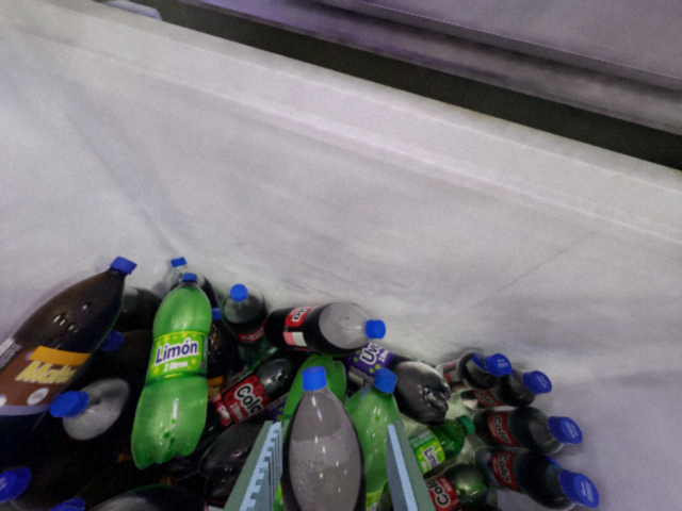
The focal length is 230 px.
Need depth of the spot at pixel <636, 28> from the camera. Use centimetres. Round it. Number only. 12
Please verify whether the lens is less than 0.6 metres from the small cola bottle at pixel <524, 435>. yes
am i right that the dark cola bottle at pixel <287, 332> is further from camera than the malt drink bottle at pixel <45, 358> yes
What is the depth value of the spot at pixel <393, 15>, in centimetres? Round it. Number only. 17
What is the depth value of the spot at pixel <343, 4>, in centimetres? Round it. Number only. 18
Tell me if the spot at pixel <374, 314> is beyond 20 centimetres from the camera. yes
